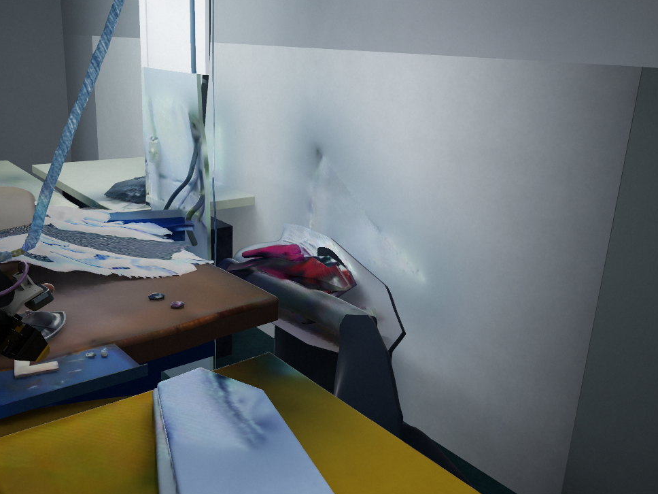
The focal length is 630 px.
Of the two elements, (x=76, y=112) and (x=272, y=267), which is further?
(x=272, y=267)

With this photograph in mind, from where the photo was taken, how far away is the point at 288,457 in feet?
2.796

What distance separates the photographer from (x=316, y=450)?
3.031 feet

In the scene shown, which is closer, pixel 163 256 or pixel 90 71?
pixel 90 71

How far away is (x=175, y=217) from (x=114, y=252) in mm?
355

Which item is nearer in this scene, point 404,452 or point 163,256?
point 404,452

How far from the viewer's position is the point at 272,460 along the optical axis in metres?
0.845

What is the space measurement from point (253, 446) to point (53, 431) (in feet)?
1.015

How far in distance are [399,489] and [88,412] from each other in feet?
1.622

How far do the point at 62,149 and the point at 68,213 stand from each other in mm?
801

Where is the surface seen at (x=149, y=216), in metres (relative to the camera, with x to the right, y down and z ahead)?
(-0.594, -0.100, 2.079)

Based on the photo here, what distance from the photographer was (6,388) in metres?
1.127

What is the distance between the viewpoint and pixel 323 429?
0.974 meters

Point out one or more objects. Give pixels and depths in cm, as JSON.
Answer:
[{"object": "white block", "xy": [21, 371], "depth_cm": 117.5}, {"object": "pale rectangular slab", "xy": [166, 479], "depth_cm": 81.6}]

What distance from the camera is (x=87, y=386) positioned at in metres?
1.139

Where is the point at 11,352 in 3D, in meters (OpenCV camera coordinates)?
(-0.544, 0.180, 1.078)

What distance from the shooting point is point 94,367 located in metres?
1.214

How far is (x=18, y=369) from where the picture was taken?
117.9 centimetres
